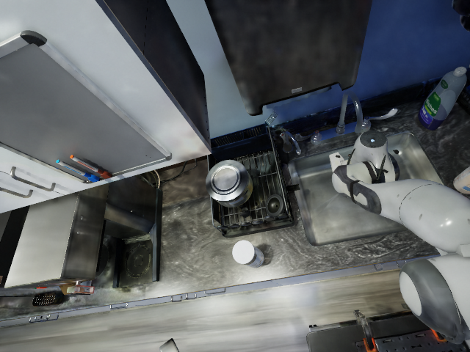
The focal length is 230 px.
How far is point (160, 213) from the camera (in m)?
1.133
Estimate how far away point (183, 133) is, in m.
0.541
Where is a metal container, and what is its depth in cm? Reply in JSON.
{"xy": [234, 192], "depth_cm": 82.4}
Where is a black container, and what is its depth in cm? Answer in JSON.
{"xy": [241, 145], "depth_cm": 99.8}
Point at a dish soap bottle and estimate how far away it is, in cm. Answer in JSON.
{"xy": [443, 100], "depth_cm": 81.1}
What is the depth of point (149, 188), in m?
1.110
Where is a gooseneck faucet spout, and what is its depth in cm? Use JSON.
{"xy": [341, 123], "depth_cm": 97.1}
